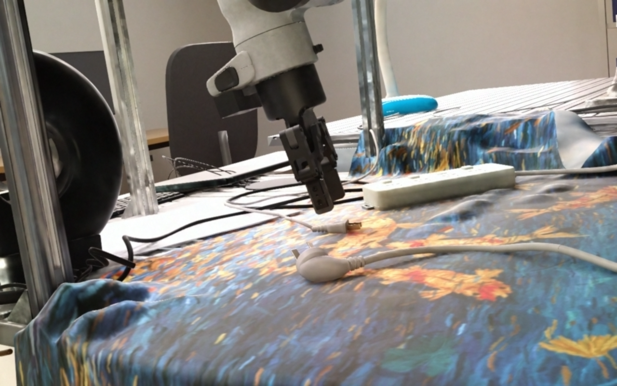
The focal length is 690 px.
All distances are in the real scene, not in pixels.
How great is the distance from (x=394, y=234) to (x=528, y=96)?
3.664 ft

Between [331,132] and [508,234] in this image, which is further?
[331,132]

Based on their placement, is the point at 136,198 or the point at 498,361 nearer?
the point at 498,361

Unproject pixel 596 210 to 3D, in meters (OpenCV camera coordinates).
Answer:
(0.323, 0.019, 0.778)

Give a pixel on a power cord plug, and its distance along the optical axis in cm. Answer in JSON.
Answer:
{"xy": [314, 260], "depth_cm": 63.3}

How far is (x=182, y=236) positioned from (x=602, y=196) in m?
0.527

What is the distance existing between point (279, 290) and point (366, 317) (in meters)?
0.121

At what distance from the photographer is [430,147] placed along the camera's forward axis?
3.945 feet

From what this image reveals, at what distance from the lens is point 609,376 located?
0.390 m

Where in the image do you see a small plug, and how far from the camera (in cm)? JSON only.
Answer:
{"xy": [344, 229], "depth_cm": 82.1}

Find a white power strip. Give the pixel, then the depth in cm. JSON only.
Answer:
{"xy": [418, 191], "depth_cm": 92.8}

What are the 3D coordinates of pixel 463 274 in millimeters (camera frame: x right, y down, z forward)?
(136, 71, 609)

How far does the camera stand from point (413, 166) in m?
1.217

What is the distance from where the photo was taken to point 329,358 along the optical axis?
0.464m

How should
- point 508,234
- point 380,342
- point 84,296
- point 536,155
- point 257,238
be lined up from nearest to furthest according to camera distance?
point 380,342 → point 84,296 → point 508,234 → point 257,238 → point 536,155

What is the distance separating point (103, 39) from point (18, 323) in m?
0.565

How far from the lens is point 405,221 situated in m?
0.848

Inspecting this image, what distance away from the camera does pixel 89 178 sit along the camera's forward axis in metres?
0.770

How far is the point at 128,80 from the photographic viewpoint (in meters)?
1.085

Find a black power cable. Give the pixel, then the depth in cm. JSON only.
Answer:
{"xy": [129, 249], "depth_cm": 74.8}

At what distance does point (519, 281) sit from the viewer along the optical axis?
0.570m
